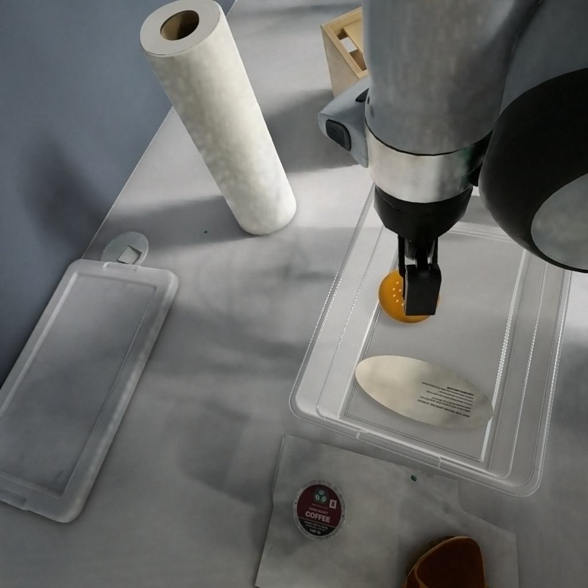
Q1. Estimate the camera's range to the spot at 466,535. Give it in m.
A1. It's roughly 0.395 meters from the lens.

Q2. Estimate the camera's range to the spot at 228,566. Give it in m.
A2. It's roughly 0.434 meters from the lens.

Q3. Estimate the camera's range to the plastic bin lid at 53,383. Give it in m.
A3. It's roughly 0.583 meters from the lens.

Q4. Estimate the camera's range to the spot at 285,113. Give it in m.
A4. It's roughly 0.745 meters from the lens.

